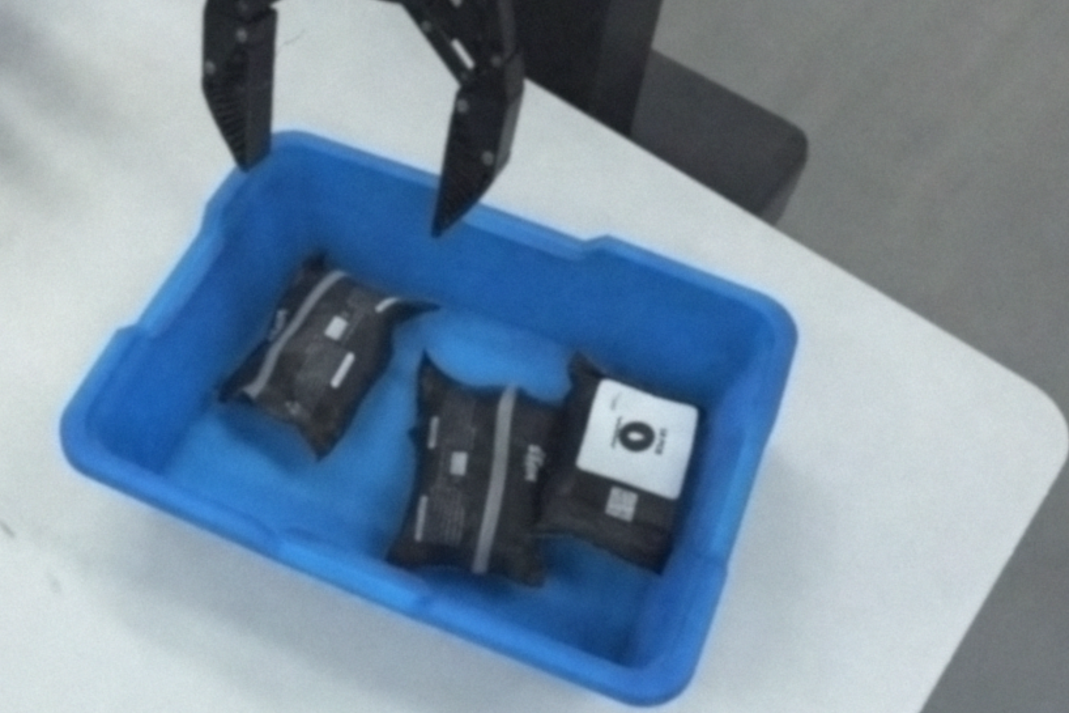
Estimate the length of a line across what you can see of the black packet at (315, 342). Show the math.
Actual span ≈ 7.5 cm
Edges: (273, 311), (375, 386)
Span in the image = sqrt((375 - 273)^2 + (386 - 311)^2) = 127 px
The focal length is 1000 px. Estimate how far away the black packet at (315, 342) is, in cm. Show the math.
Distance = focal length * actual span / span in the image = 1000 * 7.5 / 127 = 59.1 cm
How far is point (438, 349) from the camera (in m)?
0.599
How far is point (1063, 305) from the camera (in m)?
1.591
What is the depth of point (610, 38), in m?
1.165
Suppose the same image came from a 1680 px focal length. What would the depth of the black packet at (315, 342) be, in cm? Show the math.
Distance = focal length * actual span / span in the image = 1680 * 7.5 / 127 = 99.2 cm
